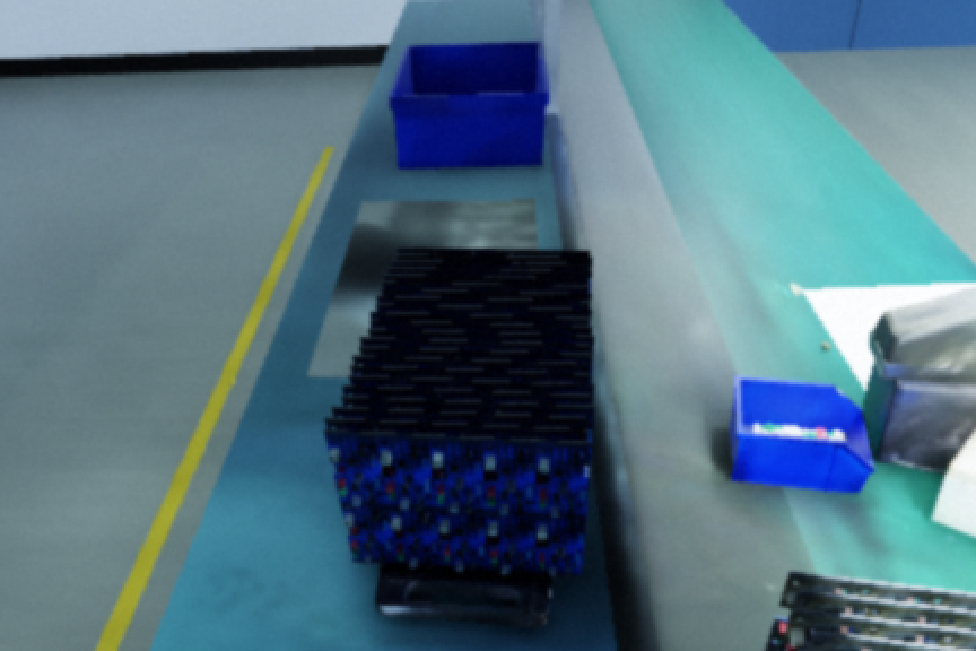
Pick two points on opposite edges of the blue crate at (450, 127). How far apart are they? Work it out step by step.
Actual span ≈ 27.6 cm
Opposite edges: (389, 107), (548, 103)
Span in pixels = √((548 - 389)² + (107 - 103)²) = 159 px
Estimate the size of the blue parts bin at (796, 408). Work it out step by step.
Actual span ≈ 13.3 cm
Opposite edges: (730, 429), (867, 441)
Span in pixels = √((867 - 730)² + (441 - 429)²) = 138 px
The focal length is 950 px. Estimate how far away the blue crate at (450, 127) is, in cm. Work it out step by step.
Distance = focal length × actual span / span in pixels = 950 × 27.6 / 159 = 164.9 cm
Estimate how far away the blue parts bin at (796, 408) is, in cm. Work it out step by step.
Distance = focal length × actual span / span in pixels = 950 × 13.3 / 138 = 91.6 cm
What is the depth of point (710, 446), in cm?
98.8
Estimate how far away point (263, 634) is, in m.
0.800
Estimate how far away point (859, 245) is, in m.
1.371
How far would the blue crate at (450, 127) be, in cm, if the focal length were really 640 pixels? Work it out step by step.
Distance = focal length × actual span / span in pixels = 640 × 27.6 / 159 = 111.1 cm
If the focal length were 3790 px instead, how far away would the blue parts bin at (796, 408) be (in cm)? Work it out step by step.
Distance = focal length × actual span / span in pixels = 3790 × 13.3 / 138 = 365.3 cm
